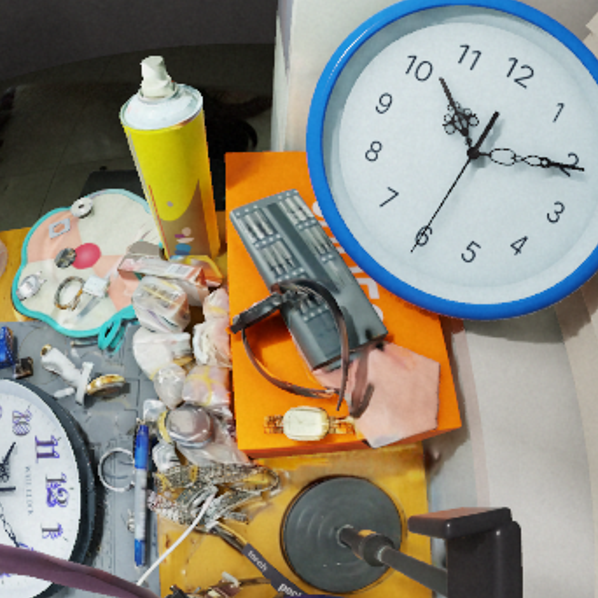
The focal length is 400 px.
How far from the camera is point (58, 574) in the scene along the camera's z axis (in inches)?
2.35

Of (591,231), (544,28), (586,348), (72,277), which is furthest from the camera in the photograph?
(72,277)

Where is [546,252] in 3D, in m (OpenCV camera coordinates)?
(0.192, -0.040, 0.267)

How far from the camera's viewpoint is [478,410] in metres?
0.287

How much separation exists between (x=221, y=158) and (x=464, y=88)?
1.411 m

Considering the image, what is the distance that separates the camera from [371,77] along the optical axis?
27.6 cm

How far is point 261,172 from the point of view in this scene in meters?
0.375

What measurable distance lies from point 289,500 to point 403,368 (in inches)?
6.61

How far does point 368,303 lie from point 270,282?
0.249 ft

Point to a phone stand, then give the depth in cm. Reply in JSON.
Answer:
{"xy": [345, 525], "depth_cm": 31.6}

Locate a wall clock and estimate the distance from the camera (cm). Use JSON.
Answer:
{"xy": [436, 170], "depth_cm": 28.3}

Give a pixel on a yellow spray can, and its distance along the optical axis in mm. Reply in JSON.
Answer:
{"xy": [187, 205], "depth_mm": 343}

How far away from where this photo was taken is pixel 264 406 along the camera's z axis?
27.1 centimetres

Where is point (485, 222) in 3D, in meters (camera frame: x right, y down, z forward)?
(0.143, -0.061, 0.280)

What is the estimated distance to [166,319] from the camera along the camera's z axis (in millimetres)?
355

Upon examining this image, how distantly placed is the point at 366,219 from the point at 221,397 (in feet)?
0.655

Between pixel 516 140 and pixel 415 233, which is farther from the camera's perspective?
pixel 415 233

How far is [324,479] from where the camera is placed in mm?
344

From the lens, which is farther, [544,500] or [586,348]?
[586,348]

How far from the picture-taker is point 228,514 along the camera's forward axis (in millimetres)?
314
